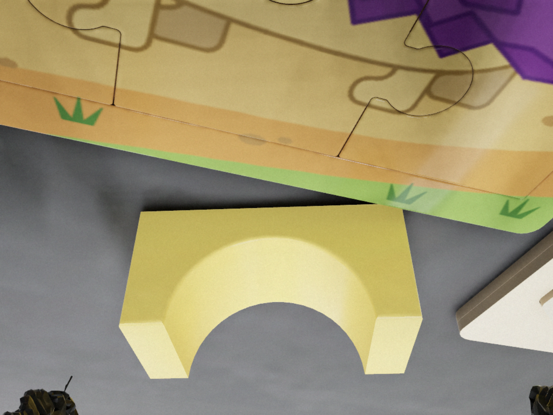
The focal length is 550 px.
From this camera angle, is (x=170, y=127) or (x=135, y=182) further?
(x=135, y=182)

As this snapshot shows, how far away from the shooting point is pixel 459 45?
0.272ft

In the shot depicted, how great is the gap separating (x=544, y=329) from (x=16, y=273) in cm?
14.5

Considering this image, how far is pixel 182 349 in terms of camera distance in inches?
4.72

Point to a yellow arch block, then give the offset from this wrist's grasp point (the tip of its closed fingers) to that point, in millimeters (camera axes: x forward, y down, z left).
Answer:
(369, 258), offset (15, -27, -15)

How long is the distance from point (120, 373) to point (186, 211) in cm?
10.2

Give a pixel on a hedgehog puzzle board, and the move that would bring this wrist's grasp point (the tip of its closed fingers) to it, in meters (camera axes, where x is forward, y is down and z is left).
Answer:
(268, 156), offset (0.006, -0.047, 0.005)

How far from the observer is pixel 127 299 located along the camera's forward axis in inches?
4.26

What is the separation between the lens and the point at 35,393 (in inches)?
3.34

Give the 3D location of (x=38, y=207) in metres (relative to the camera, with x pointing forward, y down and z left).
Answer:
(0.123, 0.000, 0.053)

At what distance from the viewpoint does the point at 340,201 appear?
12.1 centimetres

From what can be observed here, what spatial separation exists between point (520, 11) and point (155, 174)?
7.3cm

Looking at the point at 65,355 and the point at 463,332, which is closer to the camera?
the point at 463,332

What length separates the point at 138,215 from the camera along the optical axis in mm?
125

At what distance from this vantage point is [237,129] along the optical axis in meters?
0.096

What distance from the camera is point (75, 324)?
0.548ft

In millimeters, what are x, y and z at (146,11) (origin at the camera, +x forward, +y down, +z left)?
(78, -28, 19)

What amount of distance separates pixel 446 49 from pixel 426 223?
53mm

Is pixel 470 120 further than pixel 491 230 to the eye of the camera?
No
